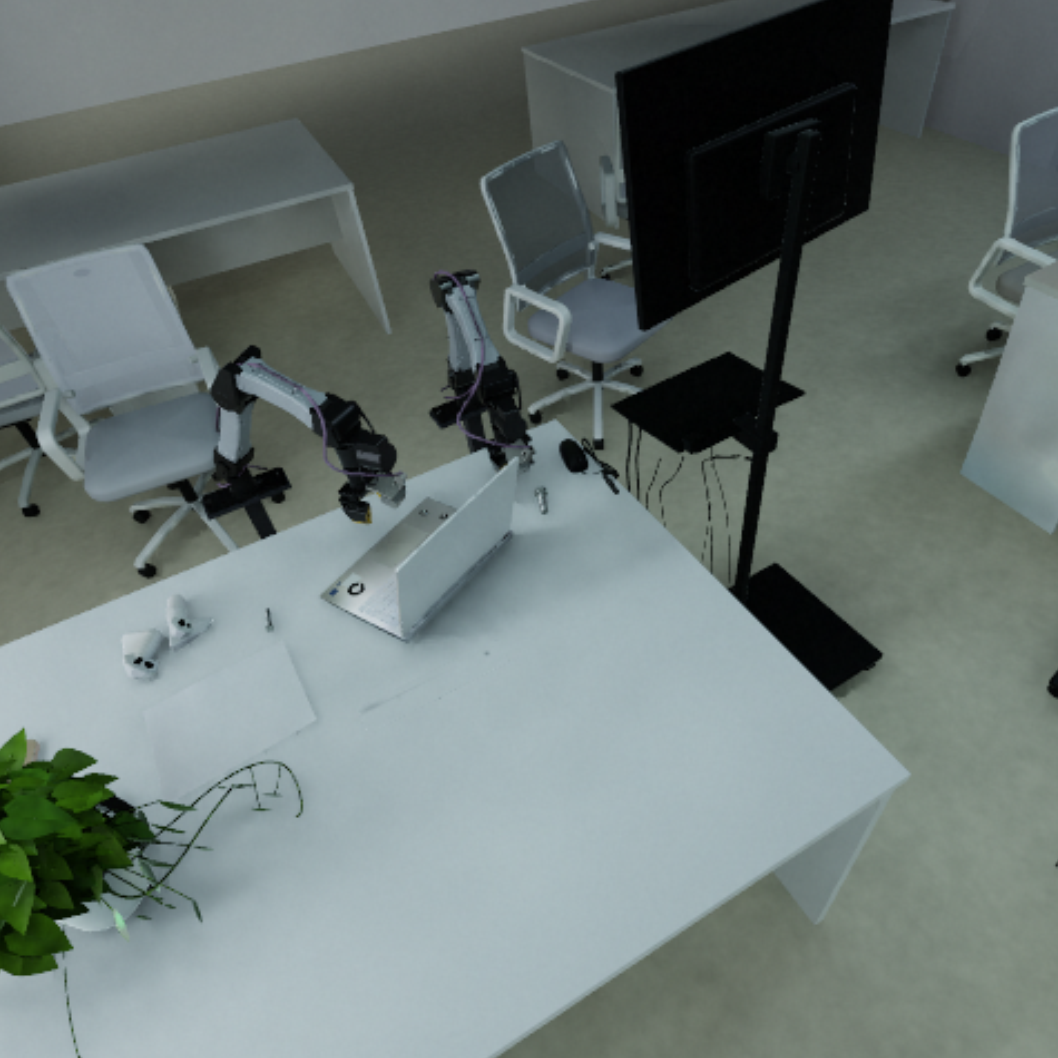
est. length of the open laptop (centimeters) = 44
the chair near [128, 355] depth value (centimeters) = 260
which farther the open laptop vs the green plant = open laptop
